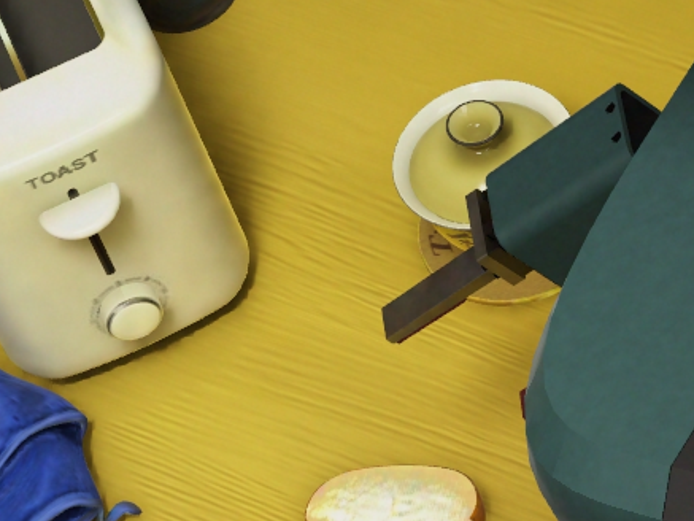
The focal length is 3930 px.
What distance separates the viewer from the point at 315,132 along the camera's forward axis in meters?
1.986

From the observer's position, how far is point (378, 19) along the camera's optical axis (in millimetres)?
2021

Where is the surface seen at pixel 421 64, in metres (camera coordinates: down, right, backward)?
(-0.100, 0.038, -1.996)

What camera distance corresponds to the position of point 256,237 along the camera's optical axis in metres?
1.954

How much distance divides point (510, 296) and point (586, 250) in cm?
66.7

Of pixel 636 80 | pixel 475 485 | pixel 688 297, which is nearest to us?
pixel 688 297

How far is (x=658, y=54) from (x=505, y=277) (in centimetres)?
33.2

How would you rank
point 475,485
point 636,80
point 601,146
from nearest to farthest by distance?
point 601,146 → point 475,485 → point 636,80

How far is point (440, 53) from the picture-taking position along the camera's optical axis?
1998mm

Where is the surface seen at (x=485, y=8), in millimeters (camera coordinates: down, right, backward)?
(-129, 71, -2008)

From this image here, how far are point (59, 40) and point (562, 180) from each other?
373 millimetres

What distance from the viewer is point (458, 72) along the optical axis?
1987 mm

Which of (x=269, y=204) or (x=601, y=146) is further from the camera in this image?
(x=269, y=204)

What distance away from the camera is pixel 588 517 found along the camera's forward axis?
117.2 centimetres

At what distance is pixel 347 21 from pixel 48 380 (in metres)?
0.252

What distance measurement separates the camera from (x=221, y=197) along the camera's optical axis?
1.893 metres

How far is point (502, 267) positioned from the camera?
1.656m

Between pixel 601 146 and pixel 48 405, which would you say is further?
pixel 48 405

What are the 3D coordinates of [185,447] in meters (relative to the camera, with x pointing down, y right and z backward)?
(0.090, -0.078, -1.887)

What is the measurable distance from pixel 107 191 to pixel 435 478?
20.2 cm

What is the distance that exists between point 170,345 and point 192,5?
0.217m

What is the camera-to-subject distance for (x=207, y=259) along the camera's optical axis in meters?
1.891

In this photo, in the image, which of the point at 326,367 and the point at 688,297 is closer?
the point at 688,297
